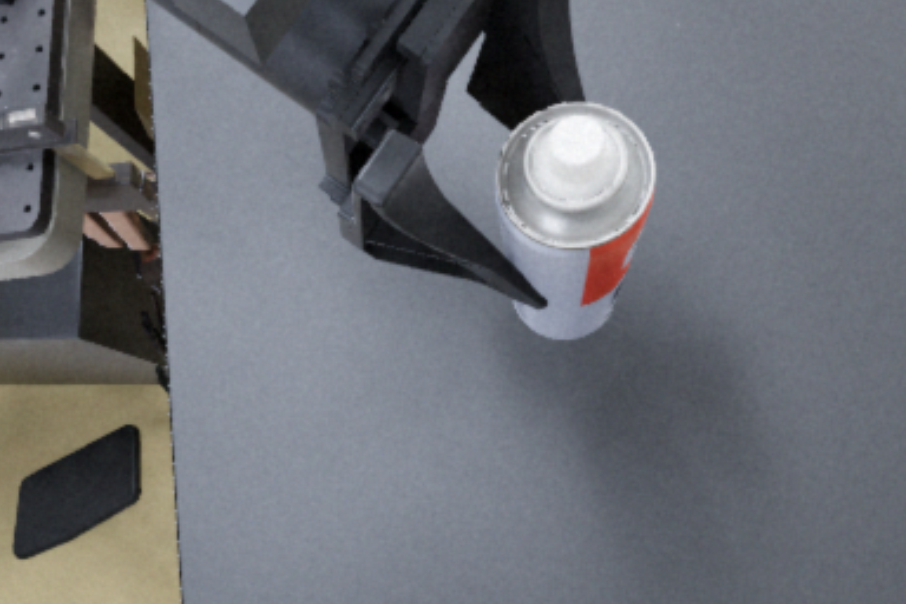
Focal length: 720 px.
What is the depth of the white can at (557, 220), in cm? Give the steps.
Physical span ≈ 4.7 cm
Opposite edges: (500, 220), (646, 220)
Span in pixels = 646 − 500 = 146 px
Distance from the camera = focal length × physical span ÷ span in pixels = 720 × 4.7 ÷ 146 = 23.2 cm
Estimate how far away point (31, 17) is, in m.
0.510
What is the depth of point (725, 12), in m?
0.444
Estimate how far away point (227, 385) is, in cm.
44.8
